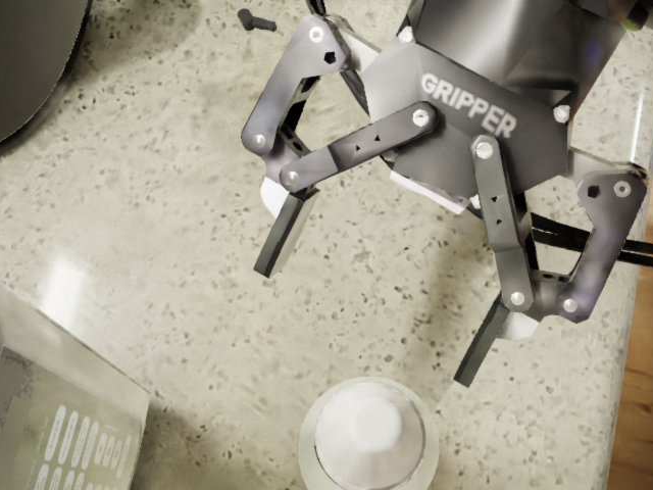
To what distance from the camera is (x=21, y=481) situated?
316mm

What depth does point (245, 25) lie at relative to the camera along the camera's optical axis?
20.87 inches

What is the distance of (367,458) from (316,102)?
0.958 feet

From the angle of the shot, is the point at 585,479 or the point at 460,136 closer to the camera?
the point at 460,136

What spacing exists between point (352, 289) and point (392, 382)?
0.165 meters

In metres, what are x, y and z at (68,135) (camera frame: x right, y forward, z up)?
(-0.139, 0.569, 0.059)

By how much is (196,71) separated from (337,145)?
20.7 centimetres

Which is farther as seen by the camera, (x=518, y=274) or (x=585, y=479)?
(x=585, y=479)

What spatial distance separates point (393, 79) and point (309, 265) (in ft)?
0.582

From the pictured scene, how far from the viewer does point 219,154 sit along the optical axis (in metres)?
0.565

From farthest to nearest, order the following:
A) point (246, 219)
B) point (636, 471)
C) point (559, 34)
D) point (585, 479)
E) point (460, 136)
point (636, 471)
point (246, 219)
point (585, 479)
point (460, 136)
point (559, 34)

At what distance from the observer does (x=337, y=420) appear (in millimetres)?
327

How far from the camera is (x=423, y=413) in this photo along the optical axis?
36.8 cm

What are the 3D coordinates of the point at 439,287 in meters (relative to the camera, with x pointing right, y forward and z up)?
(0.058, 0.544, -0.022)

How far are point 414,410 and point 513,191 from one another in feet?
0.304

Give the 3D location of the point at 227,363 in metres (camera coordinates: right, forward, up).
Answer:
(-0.050, 0.535, -0.060)

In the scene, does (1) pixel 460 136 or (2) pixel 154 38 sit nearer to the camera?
(1) pixel 460 136

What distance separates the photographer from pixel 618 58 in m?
0.577

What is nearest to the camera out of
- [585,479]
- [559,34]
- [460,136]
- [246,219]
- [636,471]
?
[559,34]

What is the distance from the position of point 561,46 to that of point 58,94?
0.313 m

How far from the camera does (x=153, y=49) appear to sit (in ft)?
1.909

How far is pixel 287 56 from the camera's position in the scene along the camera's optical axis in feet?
1.299

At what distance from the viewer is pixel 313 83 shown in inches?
16.36
